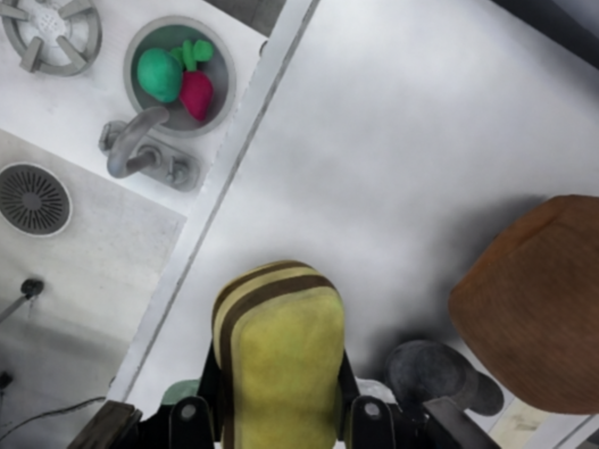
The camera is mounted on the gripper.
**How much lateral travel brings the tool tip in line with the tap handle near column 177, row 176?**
left 0.136 meters

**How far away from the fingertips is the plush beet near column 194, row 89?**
0.439 meters

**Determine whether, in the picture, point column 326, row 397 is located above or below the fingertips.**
below

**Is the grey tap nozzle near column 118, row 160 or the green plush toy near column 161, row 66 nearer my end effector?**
the grey tap nozzle

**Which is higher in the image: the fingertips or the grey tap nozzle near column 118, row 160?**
the grey tap nozzle near column 118, row 160

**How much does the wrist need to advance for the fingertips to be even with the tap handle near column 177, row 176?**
0.349 meters

